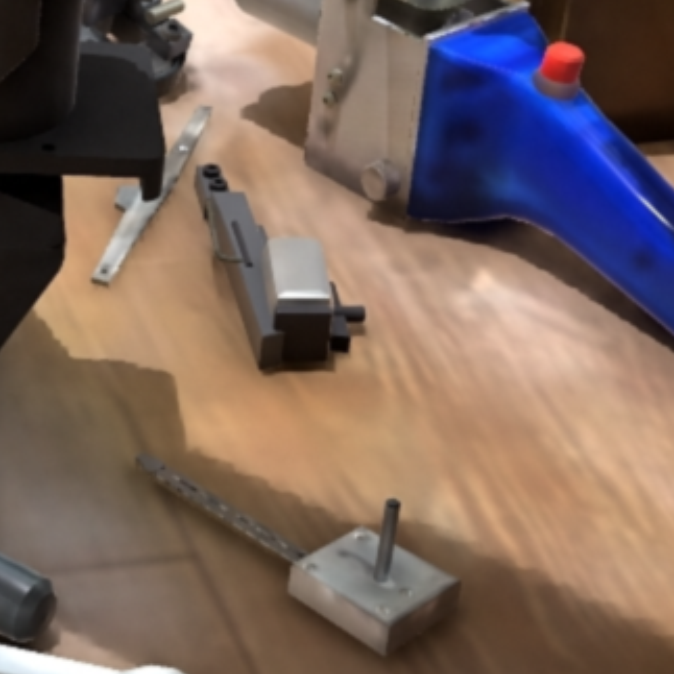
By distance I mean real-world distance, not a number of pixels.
Q: Could you work out the distance between the spot at 59,318 and the spot at 253,501?
A: Around 0.103 m
Q: Need depth of the spot at 228,401 from the camera.
A: Around 0.934 m
Q: From the camera, how far is the spot at 7,501?
A: Around 0.878 m
Q: Tell which is farther away: the spot at 157,585 or the spot at 610,286.
A: The spot at 610,286
Q: i need the depth for the spot at 59,318
A: Around 0.960 m
Q: Range to the spot at 253,501?
A: Around 0.893 m
Q: Check: the spot at 355,493 nearer than 1.8 m to camera?
A: Yes
